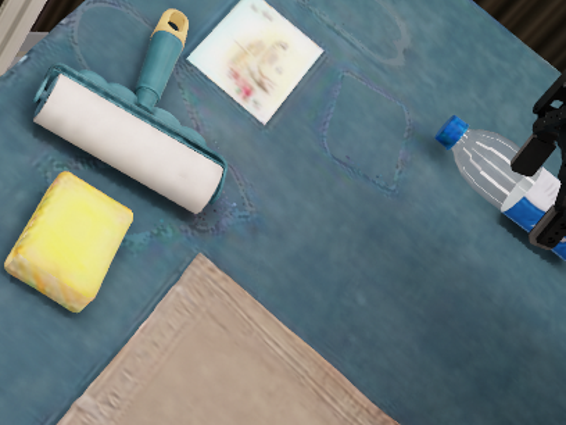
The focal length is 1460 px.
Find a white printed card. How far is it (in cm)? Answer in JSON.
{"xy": [258, 84], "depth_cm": 137.6}
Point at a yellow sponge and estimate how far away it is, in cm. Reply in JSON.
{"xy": [53, 245], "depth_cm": 111.2}
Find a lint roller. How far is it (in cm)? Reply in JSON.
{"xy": [163, 150], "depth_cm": 120.4}
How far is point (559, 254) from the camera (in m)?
1.403
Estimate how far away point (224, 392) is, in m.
1.131
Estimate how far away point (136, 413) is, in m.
1.079
